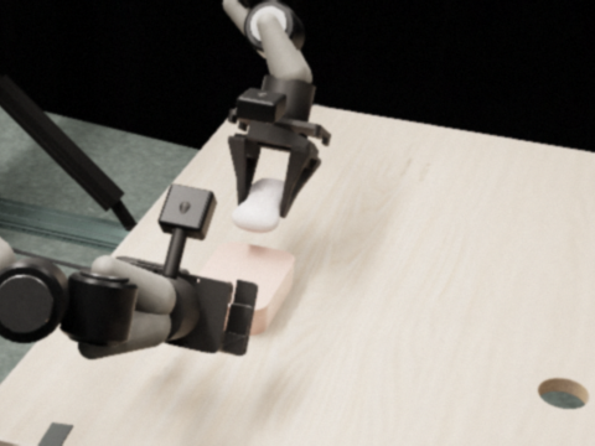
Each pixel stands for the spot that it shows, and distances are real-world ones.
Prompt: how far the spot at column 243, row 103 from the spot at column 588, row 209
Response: Roughly 1.7ft.

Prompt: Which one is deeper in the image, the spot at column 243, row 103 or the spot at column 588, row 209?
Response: The spot at column 588, row 209, by depth.

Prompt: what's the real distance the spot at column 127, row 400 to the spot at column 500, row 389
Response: Around 1.2ft.

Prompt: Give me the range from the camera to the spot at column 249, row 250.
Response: Roughly 4.7ft from the viewpoint.

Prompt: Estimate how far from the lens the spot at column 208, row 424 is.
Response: Roughly 4.1ft from the viewpoint.

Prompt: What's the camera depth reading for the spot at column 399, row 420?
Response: 4.1ft, roughly.

